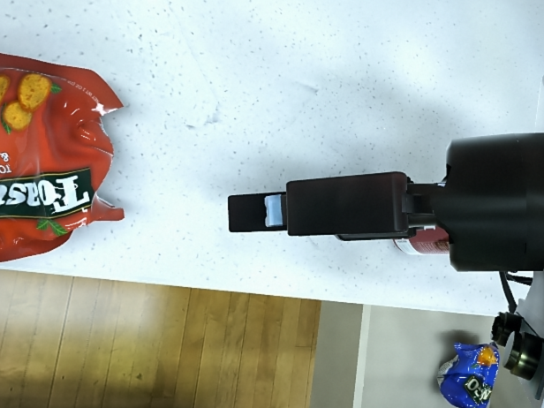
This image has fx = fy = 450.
Can you tell how far the spot at pixel <118, 310> is from the camera?
(1) 2139 mm (2) 1174 mm
(2) 1174 mm
Can you tell how far the red chip bag at <44, 179> is from the camera?
(1) 844 mm (2) 296 mm (3) 500 mm
(2) 296 mm
Can you tell how far the spot at pixel <266, 56> is from the camera?
(1) 308 mm (2) 445 mm
(2) 445 mm
Can you tell how far the blue chip bag at <469, 377> is from the camera?
(1) 670 mm (2) 332 mm
(1) 670 mm
Can you tell how far the spot at pixel <439, 395> is from the camera?
(1) 703 mm (2) 475 mm
(1) 703 mm
Can you tell how far the spot at pixel <147, 403> is from the camera?
(1) 641 mm (2) 1179 mm (3) 3997 mm (4) 2171 mm
(2) 1179 mm
Need to know how much deeper the spot at pixel <276, 392> is than the spot at pixel <5, 341>.
(1) 487 mm (2) 129 mm (3) 251 mm
(3) 251 mm
